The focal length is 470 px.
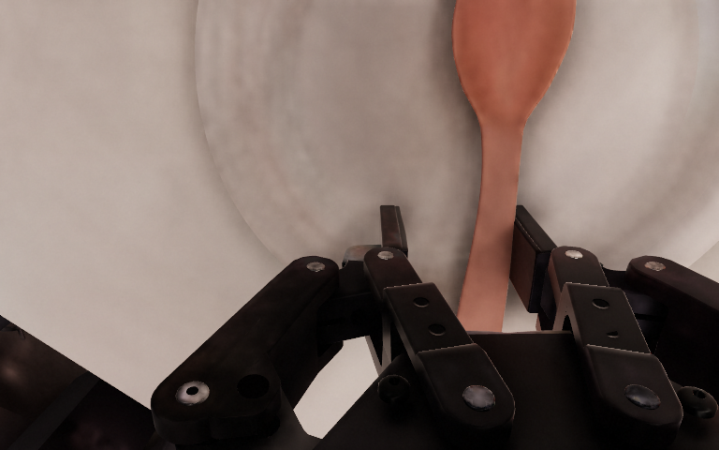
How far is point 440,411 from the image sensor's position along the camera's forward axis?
74mm

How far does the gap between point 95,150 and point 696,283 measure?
8.06 inches

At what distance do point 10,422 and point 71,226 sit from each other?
149.6 cm

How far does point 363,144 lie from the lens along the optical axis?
0.553ft

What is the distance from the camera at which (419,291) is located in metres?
0.103

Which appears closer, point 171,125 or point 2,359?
point 171,125

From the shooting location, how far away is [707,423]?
78 mm

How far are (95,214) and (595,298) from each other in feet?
0.631

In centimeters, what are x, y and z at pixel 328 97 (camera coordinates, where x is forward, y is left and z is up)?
(16.3, 1.1, 4.4)

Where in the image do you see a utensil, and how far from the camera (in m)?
[520,73], 0.146 m

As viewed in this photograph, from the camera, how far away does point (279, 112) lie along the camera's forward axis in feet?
0.545

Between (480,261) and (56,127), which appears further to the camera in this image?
(56,127)

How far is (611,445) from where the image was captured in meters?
0.074

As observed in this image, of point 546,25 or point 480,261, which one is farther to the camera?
point 480,261

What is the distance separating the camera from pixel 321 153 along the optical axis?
172 mm

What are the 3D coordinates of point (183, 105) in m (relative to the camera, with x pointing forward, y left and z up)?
(0.174, 0.065, 0.044)

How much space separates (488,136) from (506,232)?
0.106 ft

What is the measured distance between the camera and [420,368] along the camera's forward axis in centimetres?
8.3
